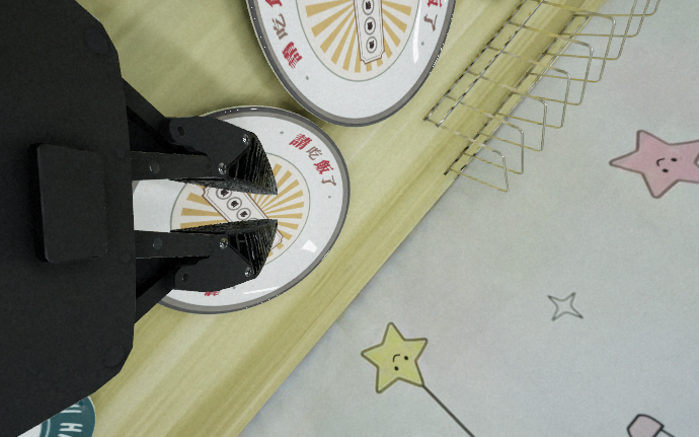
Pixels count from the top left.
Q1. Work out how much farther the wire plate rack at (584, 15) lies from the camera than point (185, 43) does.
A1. 21.8 centimetres

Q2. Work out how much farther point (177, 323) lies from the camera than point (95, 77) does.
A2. 20.4 centimetres

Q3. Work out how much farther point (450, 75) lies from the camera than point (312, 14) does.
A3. 11.4 centimetres

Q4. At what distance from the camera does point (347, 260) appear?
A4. 37.9 centimetres

